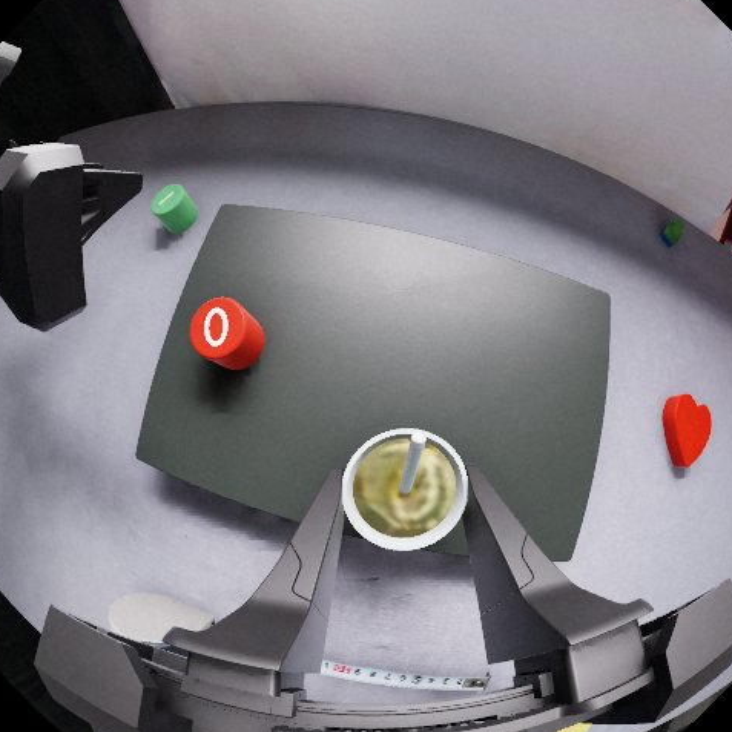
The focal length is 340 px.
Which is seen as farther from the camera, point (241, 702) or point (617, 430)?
point (617, 430)

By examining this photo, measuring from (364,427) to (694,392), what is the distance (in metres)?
0.280

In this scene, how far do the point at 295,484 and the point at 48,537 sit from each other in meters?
0.263

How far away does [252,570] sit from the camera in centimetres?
17.2

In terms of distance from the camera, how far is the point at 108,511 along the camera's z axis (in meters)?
0.177

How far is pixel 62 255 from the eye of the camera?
71 mm

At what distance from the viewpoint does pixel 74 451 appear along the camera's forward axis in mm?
185

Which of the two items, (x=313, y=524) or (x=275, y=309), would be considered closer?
(x=313, y=524)

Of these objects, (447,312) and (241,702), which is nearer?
(241,702)

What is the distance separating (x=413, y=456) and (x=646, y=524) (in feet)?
0.745

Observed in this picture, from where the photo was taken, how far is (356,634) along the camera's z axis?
163 millimetres

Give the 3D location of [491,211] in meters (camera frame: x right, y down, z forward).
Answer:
(0.091, -0.112, 0.214)

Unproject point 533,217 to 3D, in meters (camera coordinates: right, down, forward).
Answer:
(0.126, -0.112, 0.213)

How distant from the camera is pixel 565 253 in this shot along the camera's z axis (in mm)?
207

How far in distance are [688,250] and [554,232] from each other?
0.182m

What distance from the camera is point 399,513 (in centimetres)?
10.8

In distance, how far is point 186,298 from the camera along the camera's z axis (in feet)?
0.548
